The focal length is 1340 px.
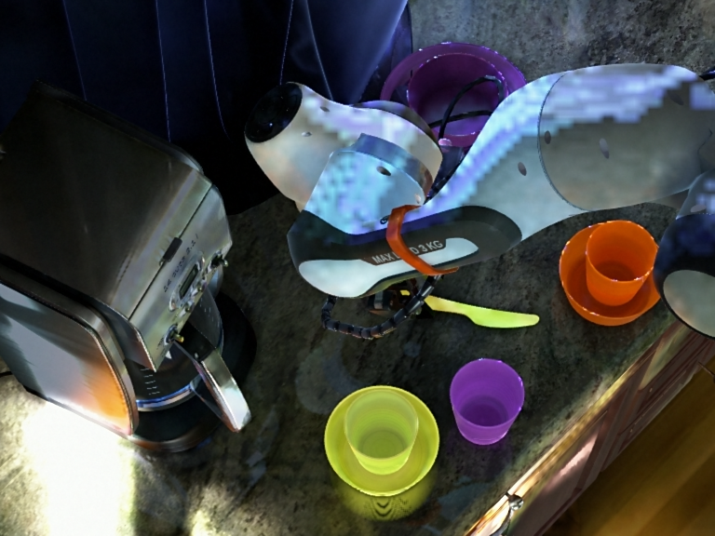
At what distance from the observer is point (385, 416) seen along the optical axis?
1.436 metres

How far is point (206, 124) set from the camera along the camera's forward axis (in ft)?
5.124

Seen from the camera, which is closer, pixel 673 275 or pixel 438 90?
pixel 673 275

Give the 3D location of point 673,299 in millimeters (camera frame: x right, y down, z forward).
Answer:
(220, 22, 934)

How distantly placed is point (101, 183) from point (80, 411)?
0.345 metres

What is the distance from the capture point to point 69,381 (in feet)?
4.454

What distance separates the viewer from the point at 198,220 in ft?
3.988

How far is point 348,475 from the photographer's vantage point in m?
1.434

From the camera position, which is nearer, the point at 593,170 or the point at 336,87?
the point at 593,170

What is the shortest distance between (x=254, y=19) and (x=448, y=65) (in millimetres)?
260

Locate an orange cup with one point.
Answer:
(636, 250)

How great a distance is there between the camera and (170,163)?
1.213 m

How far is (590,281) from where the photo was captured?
4.863 feet

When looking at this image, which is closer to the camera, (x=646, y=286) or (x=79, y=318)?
(x=79, y=318)

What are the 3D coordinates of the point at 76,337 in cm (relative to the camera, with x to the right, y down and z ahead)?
(-25.2, 6.2, 120.7)

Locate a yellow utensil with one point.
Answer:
(477,316)

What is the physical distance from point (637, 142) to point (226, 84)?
2.418 ft

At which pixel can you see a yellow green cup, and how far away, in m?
(384, 421), 1.445 m

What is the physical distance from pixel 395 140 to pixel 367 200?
6.4 cm

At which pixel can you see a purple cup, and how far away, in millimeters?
(492,402), 1466 millimeters

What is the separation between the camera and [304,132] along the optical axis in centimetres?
122.3
